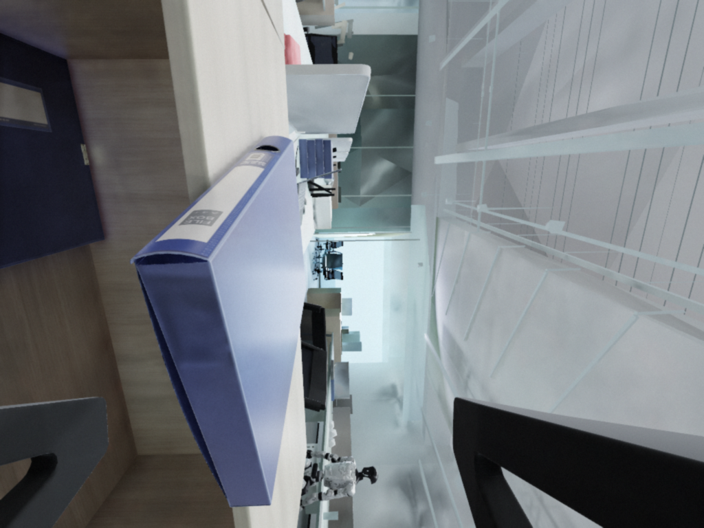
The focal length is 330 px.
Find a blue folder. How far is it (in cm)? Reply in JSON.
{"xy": [229, 381], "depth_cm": 19.9}
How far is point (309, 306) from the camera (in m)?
1.572
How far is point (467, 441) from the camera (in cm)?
7.4
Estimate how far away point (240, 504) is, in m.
0.274
